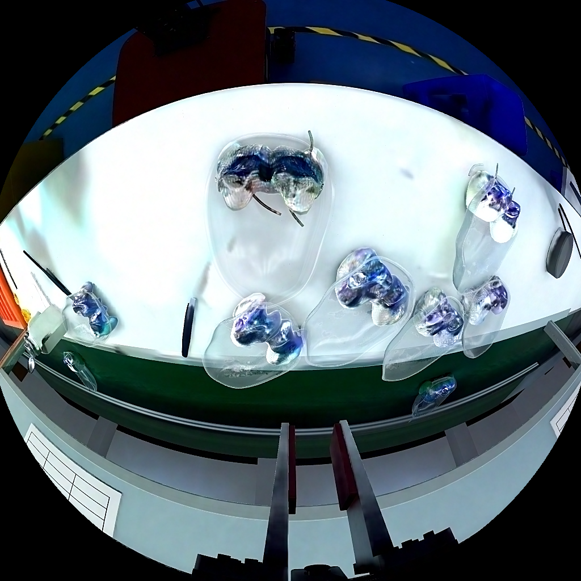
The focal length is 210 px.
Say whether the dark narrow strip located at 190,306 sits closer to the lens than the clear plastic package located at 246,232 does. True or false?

False

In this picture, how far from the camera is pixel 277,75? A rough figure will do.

About 22 inches

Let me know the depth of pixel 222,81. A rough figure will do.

About 14 inches

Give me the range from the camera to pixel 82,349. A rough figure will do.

About 13 inches

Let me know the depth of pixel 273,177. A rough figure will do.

About 6 inches

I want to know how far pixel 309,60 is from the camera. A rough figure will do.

About 20 inches

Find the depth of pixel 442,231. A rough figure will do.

About 8 inches

